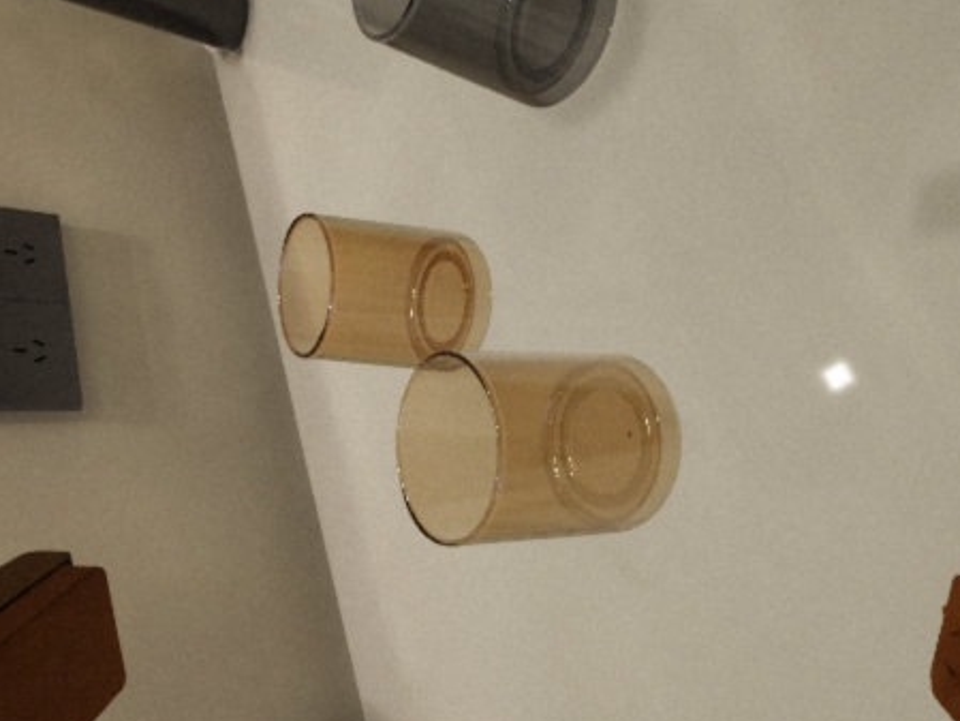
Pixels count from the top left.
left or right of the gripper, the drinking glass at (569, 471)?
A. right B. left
A
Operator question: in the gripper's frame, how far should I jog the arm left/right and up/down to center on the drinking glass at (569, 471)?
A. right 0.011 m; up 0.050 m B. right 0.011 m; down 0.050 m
B
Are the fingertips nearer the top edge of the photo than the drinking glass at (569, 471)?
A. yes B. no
B
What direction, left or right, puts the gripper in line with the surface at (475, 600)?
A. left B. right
A
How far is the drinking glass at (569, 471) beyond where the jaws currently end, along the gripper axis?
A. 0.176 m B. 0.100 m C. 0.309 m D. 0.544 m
A
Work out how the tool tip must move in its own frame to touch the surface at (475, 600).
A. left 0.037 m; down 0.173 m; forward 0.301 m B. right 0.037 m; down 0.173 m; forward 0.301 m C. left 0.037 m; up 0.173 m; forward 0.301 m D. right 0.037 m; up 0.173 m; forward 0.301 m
A
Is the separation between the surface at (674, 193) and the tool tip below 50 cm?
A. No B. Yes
B
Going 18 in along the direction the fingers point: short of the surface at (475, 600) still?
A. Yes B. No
B
